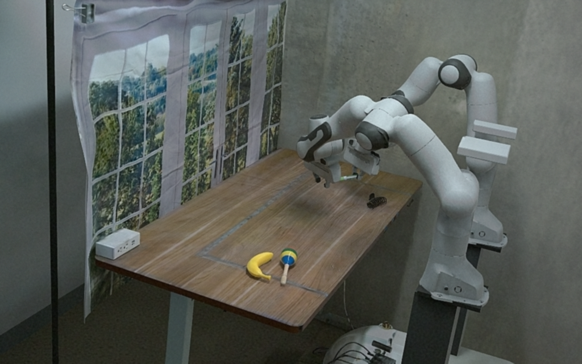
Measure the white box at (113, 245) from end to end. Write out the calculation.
Physical span ~ 15.6 cm
Edge pixels: (97, 255), (139, 232)
Span in the image = sqrt((139 - 97)**2 + (255 - 232)**2) = 48 px
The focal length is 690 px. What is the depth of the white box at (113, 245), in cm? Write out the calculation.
Distance = focal length * physical span / span in the image = 690 * 15.6 / 48 = 224.2 cm
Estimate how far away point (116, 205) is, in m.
2.29
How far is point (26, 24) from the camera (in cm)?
277.5
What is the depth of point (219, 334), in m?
3.41
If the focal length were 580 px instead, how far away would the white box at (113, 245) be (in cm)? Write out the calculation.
Distance = focal length * physical span / span in the image = 580 * 15.6 / 48 = 188.5 cm
